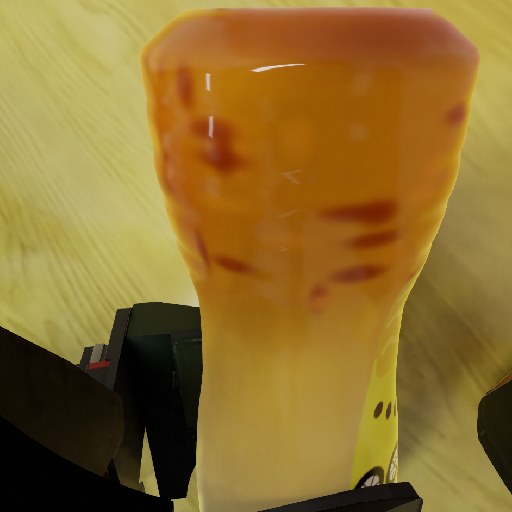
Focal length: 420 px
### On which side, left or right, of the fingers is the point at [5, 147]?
left

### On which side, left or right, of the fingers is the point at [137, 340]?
left

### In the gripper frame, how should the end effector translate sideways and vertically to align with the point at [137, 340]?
left by 57 millimetres, down by 15 millimetres

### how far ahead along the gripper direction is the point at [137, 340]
55 millimetres

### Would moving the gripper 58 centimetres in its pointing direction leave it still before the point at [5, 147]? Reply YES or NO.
NO

